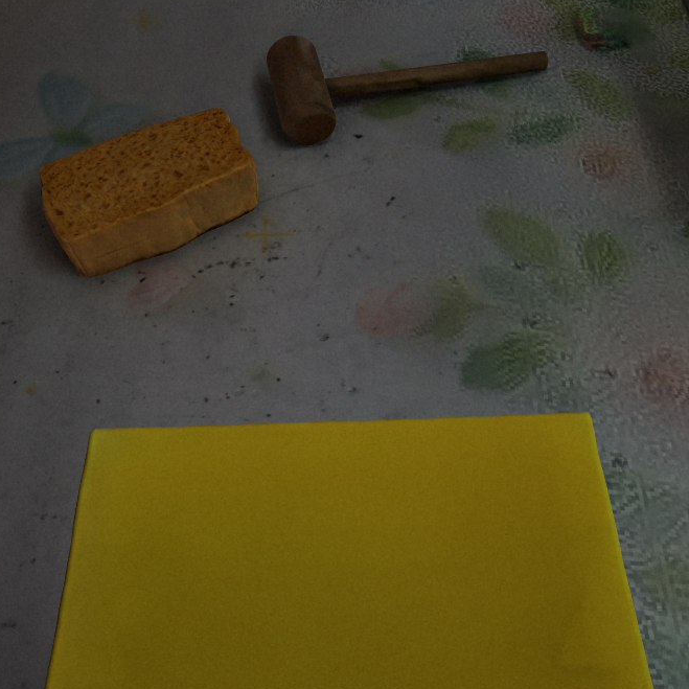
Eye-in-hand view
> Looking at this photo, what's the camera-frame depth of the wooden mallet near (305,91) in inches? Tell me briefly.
Around 18 in.
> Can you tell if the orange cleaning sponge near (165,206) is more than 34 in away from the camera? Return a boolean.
false
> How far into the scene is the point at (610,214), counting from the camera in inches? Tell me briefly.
Somewhere near 17 in.
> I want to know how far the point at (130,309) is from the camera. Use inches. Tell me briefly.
The point at (130,309) sits about 16 in away.
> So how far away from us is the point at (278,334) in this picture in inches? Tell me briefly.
Maybe 16 in.
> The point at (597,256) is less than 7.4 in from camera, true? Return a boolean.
false
